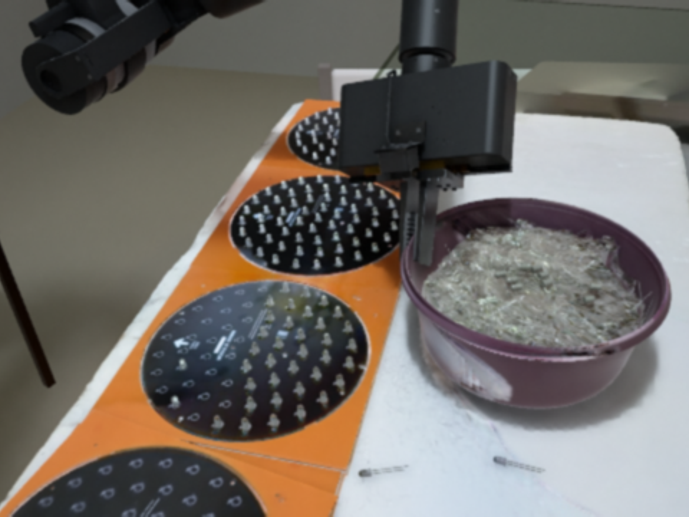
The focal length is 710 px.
Operator: I want to know how far the purple bowl near [550, 379] is from the camera. I need it in centimeters.
Robot: 48.7cm
Operator: Depth reading at the spot at pixel [554, 234] (centimeters)?
Robot: 59.8cm
Operator: Based on this photo, what's the distance between the orange black board near [306, 471] and the purple bowl near [550, 379] (centimeters)?
Robot: 18.1cm
Operator: Say the depth of the orange black board near [306, 471]. I need it in centimeters.
Robot: 49.5cm
Operator: I'd like the distance from the camera to the spot at pixel [99, 471]. I need it in centimeters.
Robot: 49.9cm
Operator: How far apart, point to point, are the spot at pixel [655, 247] and the spot at pixel [419, 513] (centimeters)?
Robot: 38.4cm
Operator: Depth reading at the spot at pixel [419, 513] (centimeters)?
Robot: 46.8cm
Operator: the spot at pixel [454, 99] further than 33cm from cam
Robot: Yes
